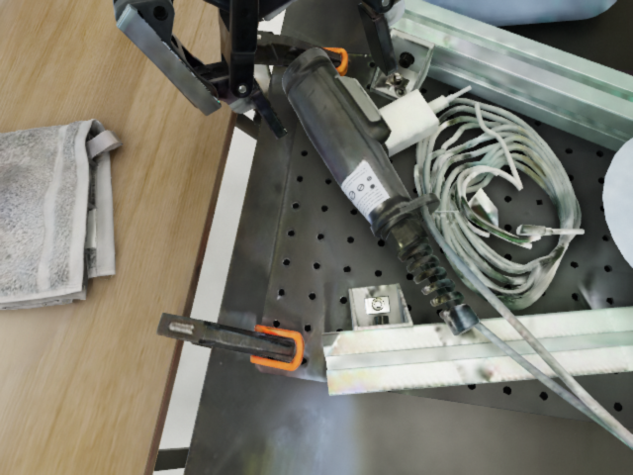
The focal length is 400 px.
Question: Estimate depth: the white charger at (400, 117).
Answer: 34.1 cm

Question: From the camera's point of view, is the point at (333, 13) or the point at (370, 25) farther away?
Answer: the point at (333, 13)

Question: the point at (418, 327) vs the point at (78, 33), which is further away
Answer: the point at (78, 33)

